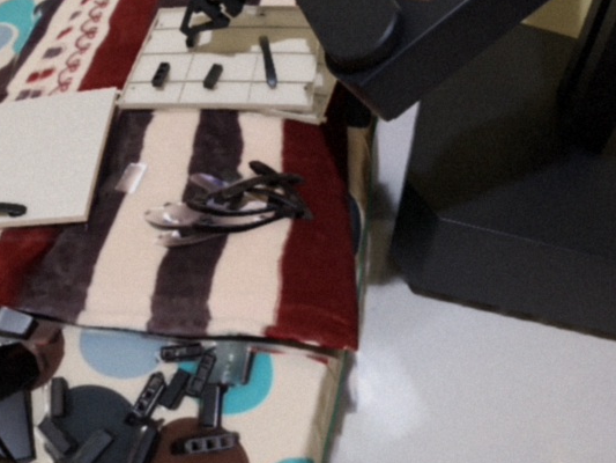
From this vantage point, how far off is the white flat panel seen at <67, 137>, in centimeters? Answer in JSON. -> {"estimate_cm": 68.2}
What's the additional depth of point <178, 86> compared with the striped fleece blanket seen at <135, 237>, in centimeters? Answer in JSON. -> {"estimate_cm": 15.6}
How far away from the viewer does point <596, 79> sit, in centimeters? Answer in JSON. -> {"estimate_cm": 76.4}
